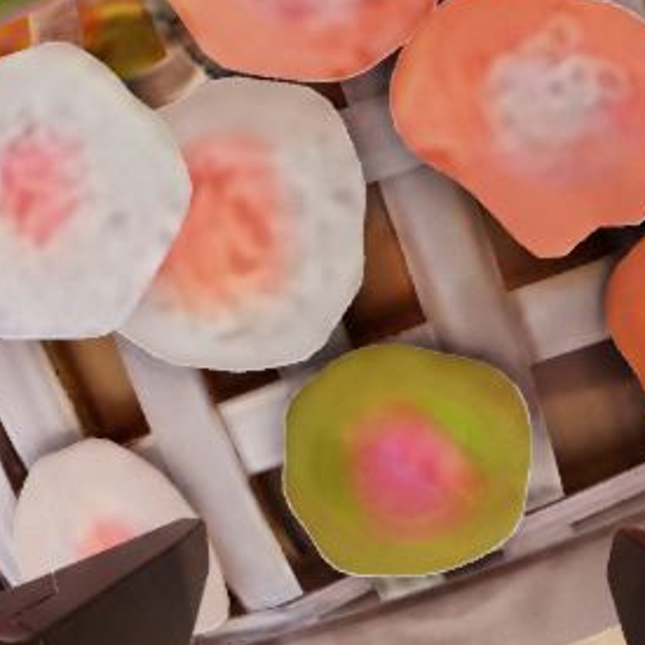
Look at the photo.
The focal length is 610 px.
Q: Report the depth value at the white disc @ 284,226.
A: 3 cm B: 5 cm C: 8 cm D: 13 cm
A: D
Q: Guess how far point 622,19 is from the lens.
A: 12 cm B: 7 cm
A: A
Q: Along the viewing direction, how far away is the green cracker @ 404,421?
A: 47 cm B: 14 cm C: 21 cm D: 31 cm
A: B
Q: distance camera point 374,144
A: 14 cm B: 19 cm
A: A
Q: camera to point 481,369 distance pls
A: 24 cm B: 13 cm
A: B
